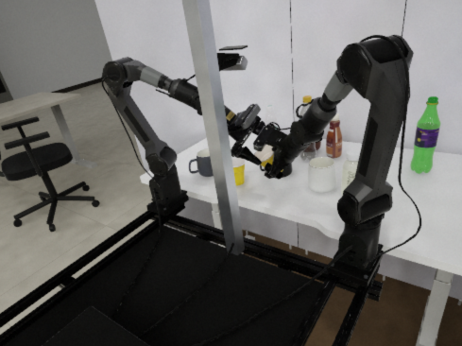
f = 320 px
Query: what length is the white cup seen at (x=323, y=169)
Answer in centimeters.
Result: approx. 12.4 cm
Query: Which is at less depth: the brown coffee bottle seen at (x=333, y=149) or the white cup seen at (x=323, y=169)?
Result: the white cup
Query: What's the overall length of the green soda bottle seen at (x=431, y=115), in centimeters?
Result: approx. 24.5 cm
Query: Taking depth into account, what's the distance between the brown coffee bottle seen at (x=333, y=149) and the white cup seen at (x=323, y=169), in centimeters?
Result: approx. 25.8 cm
